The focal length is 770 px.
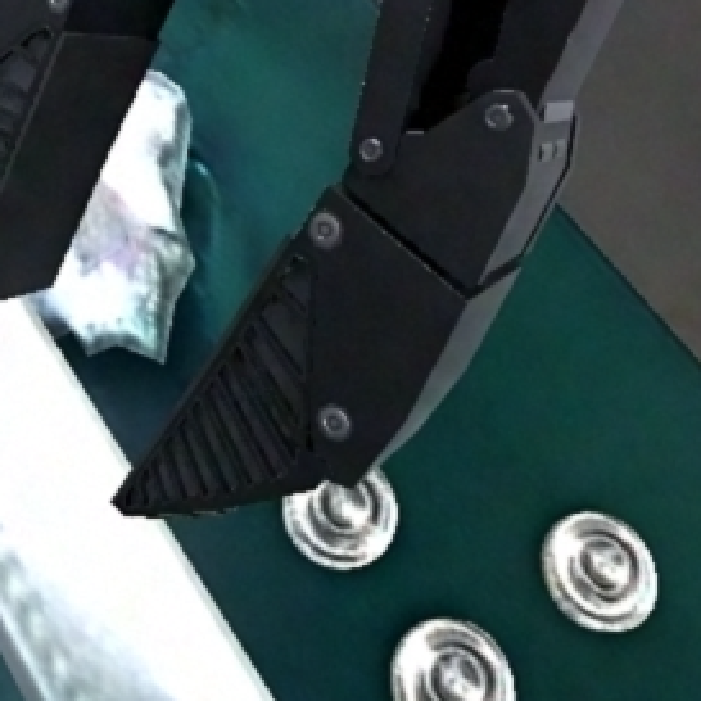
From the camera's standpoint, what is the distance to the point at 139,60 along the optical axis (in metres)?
0.14

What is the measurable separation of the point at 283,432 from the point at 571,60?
2.52 inches

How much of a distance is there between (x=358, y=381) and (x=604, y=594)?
0.603ft

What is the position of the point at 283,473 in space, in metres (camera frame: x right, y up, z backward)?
(-0.011, -0.018, -0.119)

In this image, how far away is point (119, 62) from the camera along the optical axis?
13.1 cm

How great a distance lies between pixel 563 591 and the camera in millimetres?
261

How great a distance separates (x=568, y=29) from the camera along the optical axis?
0.09 m

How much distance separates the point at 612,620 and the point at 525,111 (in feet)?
0.69

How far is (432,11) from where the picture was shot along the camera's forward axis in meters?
0.09

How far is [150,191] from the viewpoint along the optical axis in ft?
0.81

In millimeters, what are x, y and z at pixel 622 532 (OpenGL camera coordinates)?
(83, -56, -274)

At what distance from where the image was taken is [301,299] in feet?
0.36

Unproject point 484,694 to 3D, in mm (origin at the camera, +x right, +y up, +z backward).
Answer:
(35, -96, -241)

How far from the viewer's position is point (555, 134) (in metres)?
0.10

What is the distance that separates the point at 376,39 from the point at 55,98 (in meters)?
0.06

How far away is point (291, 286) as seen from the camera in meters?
0.11
